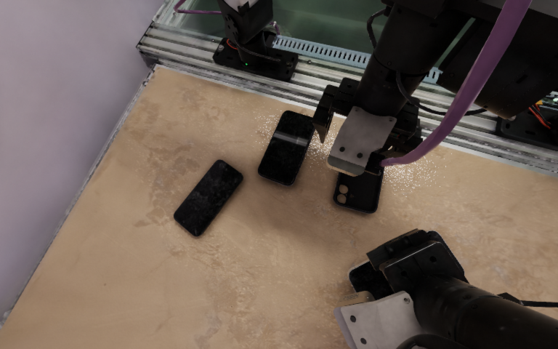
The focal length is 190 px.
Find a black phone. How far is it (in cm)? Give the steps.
Position in the image: (205, 195)
Endpoints: (184, 228), (233, 167)
Apparent size = √((233 - 184)² + (228 - 167)²) = 78 px
Actual size ≈ 14.7 cm
Depth = focal length · actual size / apparent size = 190 · 14.7 / 78 = 35.8 cm
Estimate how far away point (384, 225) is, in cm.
33.5
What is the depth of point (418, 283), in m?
0.183
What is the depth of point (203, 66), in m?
0.477
